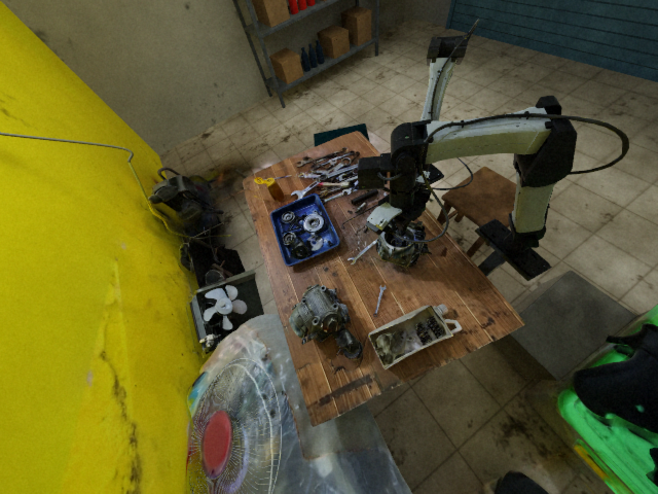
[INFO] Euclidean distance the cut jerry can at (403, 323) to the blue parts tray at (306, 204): 58.8 cm
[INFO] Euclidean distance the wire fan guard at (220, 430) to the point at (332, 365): 41.1 cm
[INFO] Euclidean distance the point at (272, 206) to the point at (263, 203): 5.6 cm
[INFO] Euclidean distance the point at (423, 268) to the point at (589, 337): 92.4 cm
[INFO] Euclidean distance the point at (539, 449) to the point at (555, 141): 139.1 cm
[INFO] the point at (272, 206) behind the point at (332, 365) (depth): 33.4 cm
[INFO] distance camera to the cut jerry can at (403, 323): 65.7 cm
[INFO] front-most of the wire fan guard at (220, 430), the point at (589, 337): the wire fan guard at (220, 430)
